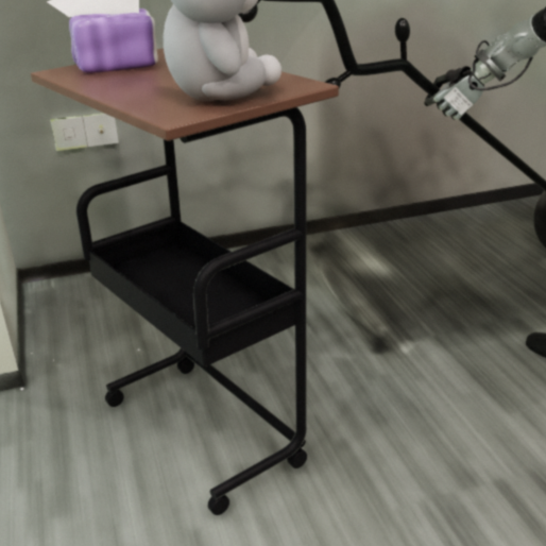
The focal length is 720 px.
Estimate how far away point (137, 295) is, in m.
1.294
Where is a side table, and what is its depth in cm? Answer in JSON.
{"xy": [219, 293], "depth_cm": 135.8}
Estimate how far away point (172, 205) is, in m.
1.499
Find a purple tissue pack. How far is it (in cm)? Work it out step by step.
Pixel: (126, 29)
Edge pixels: (70, 33), (154, 24)
Size in pixels = sqrt((154 - 70)**2 + (33 - 24)**2) = 84 px
Real size ~ 13.5 cm
Depth = focal length * real size / size in pixels = 720 * 13.5 / 84 = 115.7 cm
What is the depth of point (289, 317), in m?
1.247
